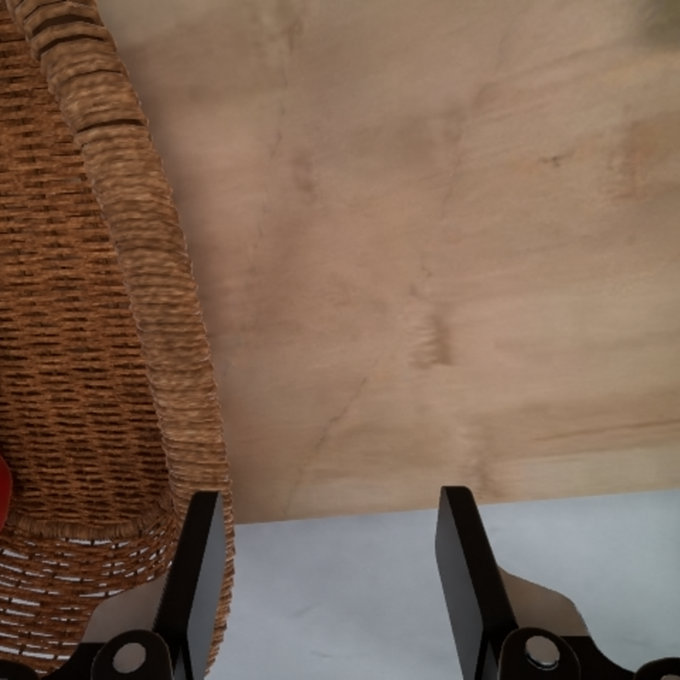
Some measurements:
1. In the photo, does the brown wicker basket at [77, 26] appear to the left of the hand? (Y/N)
Y
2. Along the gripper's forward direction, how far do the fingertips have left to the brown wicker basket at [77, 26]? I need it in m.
0.043 m
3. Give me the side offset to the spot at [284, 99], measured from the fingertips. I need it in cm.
left by 1.5 cm
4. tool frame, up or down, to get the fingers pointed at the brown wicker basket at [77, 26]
up
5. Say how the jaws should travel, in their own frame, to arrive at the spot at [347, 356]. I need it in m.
right by 0.009 m / down by 0.015 m / forward by 0.108 m
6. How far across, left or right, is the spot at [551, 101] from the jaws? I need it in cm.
right by 7.1 cm
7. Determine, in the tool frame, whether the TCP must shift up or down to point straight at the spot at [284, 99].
up
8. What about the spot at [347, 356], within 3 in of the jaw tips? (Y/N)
N
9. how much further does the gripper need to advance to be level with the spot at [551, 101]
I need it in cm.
9.3 cm
